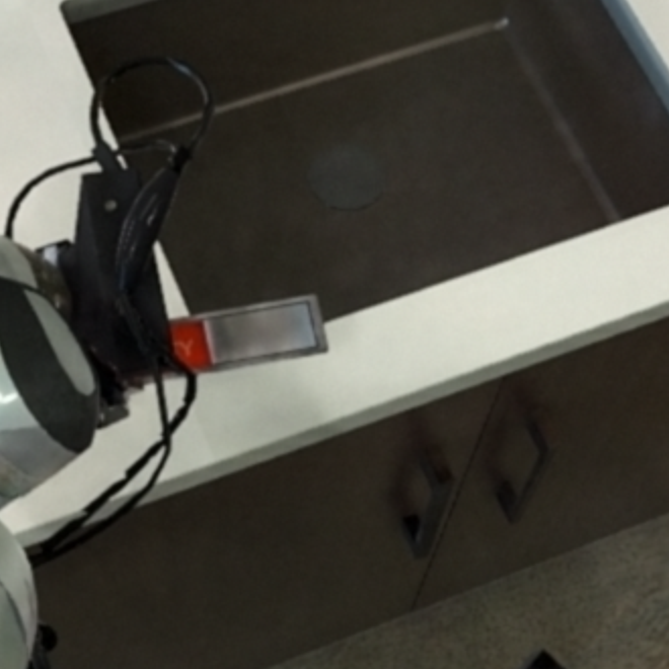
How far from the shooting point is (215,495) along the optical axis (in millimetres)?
1258

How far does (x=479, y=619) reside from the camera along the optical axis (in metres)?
2.000

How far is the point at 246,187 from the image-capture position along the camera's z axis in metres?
1.572

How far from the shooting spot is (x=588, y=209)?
5.207 feet

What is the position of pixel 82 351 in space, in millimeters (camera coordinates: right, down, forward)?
(-144, 10, 811)

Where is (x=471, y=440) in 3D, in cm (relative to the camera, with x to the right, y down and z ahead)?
(13.7, 10.7, 141.0)

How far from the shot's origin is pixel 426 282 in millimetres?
1530

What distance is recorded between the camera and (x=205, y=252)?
1530mm

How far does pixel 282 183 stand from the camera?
5.176 ft

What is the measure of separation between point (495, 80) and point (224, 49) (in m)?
0.327

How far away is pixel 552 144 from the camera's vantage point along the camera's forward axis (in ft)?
5.332

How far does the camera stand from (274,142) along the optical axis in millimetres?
1602

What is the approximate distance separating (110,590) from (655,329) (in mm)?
582

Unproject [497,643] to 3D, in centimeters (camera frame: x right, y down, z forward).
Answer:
(23.2, 44.0, 198.5)
